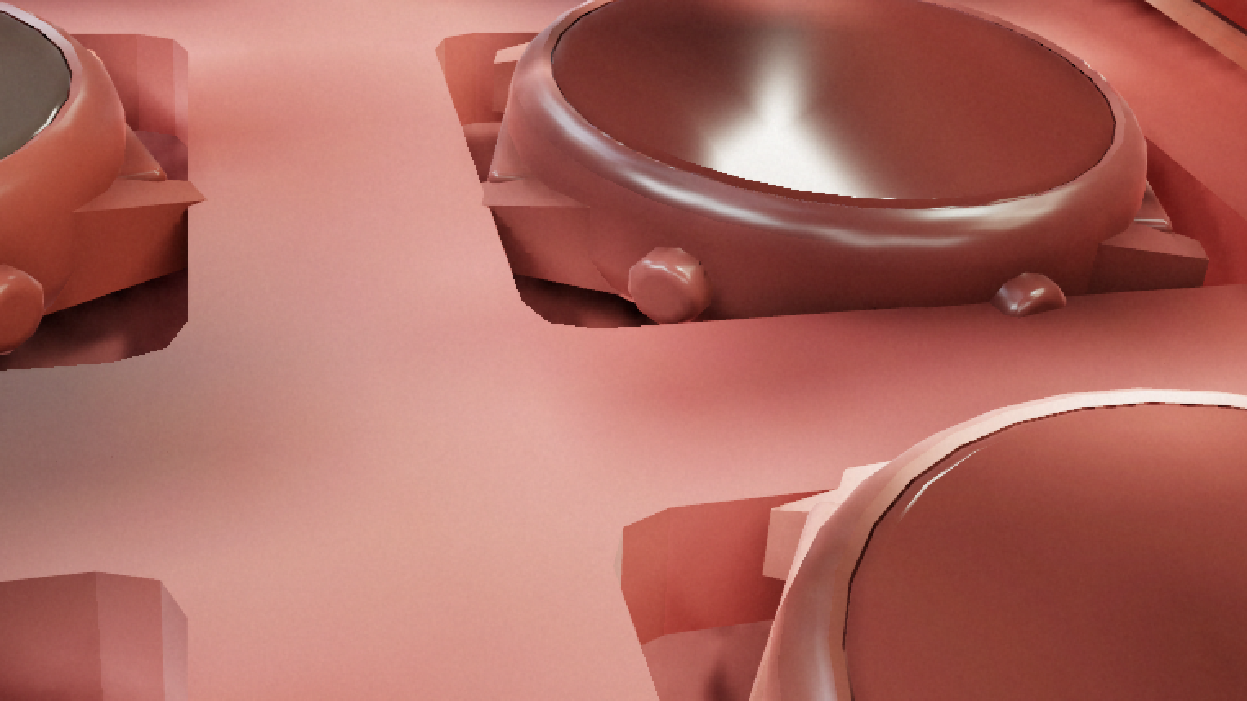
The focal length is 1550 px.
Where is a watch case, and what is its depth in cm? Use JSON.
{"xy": [782, 116], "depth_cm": 11.4}
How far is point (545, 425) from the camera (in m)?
0.087
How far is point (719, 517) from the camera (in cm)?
8.3
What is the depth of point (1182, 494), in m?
0.078
